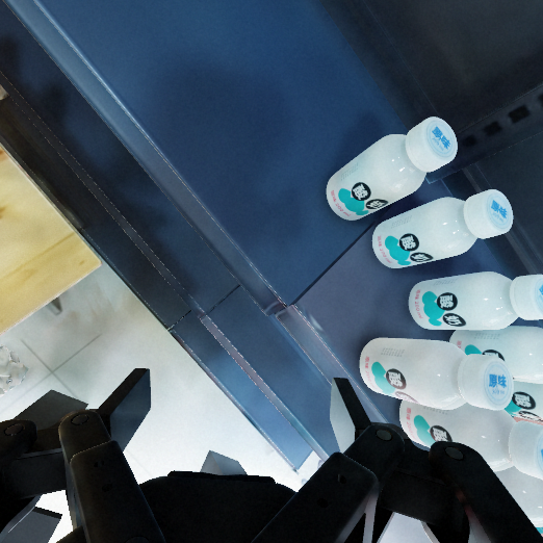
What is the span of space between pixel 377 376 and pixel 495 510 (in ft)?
0.796

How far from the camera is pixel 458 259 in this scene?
17.22 inches

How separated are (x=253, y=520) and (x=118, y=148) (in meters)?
0.773

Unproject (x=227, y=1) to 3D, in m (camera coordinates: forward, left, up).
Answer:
(0.349, 0.051, 0.301)

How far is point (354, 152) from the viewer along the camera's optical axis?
1.277 feet

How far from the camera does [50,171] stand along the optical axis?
3.140 ft

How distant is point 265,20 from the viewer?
14.45 inches

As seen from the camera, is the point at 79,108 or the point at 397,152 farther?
the point at 79,108

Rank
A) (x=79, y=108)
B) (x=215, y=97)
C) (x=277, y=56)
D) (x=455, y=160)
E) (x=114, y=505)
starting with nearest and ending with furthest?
1. (x=114, y=505)
2. (x=215, y=97)
3. (x=277, y=56)
4. (x=455, y=160)
5. (x=79, y=108)

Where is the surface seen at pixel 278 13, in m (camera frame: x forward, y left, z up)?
(0.376, -0.006, 0.308)

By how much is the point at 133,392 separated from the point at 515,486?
0.352 metres

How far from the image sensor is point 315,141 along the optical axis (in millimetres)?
368

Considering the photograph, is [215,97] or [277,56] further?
[277,56]

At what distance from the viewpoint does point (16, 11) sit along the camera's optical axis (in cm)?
28.0

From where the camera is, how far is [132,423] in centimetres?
12.5

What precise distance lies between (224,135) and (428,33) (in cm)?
25.3

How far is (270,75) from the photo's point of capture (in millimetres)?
357
